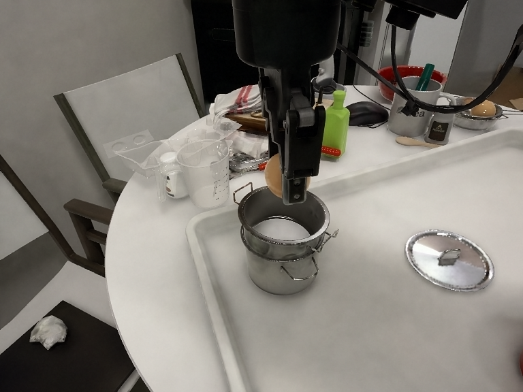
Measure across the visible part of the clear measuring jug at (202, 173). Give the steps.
Physical span: about 10.9 cm
Endpoints: (154, 170), (228, 175)
Span in pixels = sqrt((228 - 154)^2 + (175 - 170)^2) = 74 px
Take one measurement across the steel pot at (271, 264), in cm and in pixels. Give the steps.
Physical span: about 8.8 cm
Endpoints: (245, 255), (314, 280)
Span in pixels = sqrt((314 - 245)^2 + (280 - 255)^2) = 73 px
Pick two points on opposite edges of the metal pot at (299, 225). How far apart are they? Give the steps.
Physical span: about 10.5 cm
Endpoints: (238, 217), (338, 231)
Span in pixels = sqrt((338 - 238)^2 + (231 - 217)^2) = 101 px
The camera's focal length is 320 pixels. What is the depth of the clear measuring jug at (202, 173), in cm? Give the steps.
Distance from the camera = focal length * physical span / span in pixels = 320 * 10.9 / 74 = 47.1 cm
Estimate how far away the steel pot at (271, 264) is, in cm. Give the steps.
Distance from the camera = focal length * physical span / span in pixels = 320 * 8.8 / 73 = 38.6 cm
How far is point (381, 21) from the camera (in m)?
1.28
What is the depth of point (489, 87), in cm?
25.1
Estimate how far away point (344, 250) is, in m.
0.43
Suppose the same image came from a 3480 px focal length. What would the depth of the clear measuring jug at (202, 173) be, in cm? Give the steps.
Distance from the camera = focal length * physical span / span in pixels = 3480 * 10.9 / 74 = 512.6 cm
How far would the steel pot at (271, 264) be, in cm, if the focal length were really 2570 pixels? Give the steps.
Distance from the camera = focal length * physical span / span in pixels = 2570 * 8.8 / 73 = 309.8 cm
